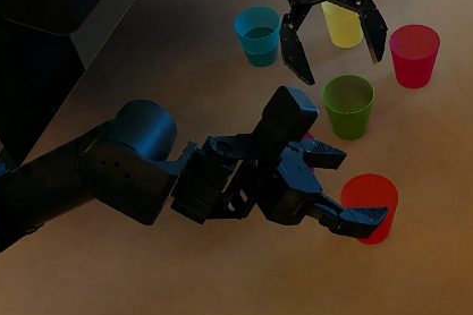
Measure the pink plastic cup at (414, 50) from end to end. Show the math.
Actual span ≈ 10.0 cm
Edges: (414, 25), (414, 88)
Span in the image = 88 - 25 = 63 px
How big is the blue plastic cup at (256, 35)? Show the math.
Actual span ≈ 10.0 cm
Edges: (256, 7), (256, 66)
Span in the image = 66 - 7 = 59 px
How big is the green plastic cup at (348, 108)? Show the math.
Actual span ≈ 10.1 cm
Edges: (348, 75), (348, 140)
Span in the image = 140 - 75 = 65 px
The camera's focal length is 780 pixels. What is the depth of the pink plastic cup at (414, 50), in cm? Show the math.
Distance = focal length · actual span / span in the image = 780 · 10.0 / 63 = 123.8 cm
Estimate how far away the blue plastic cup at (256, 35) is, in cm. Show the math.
Distance = focal length · actual span / span in the image = 780 · 10.0 / 59 = 132.2 cm
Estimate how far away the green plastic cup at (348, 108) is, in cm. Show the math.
Distance = focal length · actual span / span in the image = 780 · 10.1 / 65 = 121.2 cm
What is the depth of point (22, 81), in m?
1.39
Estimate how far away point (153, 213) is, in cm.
82.1
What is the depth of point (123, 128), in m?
0.83
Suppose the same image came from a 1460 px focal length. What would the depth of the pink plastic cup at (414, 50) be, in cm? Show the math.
Distance = focal length · actual span / span in the image = 1460 · 10.0 / 63 = 231.7 cm
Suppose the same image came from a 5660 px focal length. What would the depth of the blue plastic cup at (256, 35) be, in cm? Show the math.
Distance = focal length · actual span / span in the image = 5660 · 10.0 / 59 = 959.3 cm
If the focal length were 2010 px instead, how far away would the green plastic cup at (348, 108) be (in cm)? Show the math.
Distance = focal length · actual span / span in the image = 2010 · 10.1 / 65 = 312.3 cm
